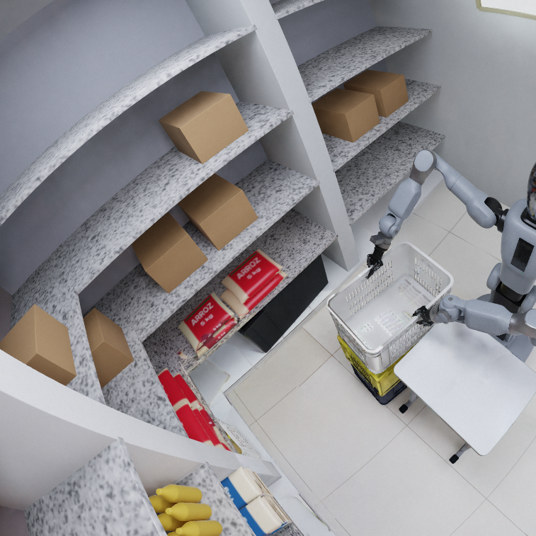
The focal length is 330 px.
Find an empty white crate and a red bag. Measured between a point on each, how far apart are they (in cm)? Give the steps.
Empty white crate: at (391, 307), depth ≈ 170.2 cm
Red bag: at (208, 345), depth ≈ 217.7 cm
Gap in the image plane ≈ 110.5 cm
Depth gap = 217.7 - 170.2 = 47.5 cm
Straight-line distance = sqrt(gap in the image plane^2 + depth gap^2) = sqrt(110.5^2 + 47.5^2) = 120.3 cm
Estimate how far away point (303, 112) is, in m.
1.69
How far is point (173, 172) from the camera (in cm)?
172.5
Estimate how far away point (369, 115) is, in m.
2.07
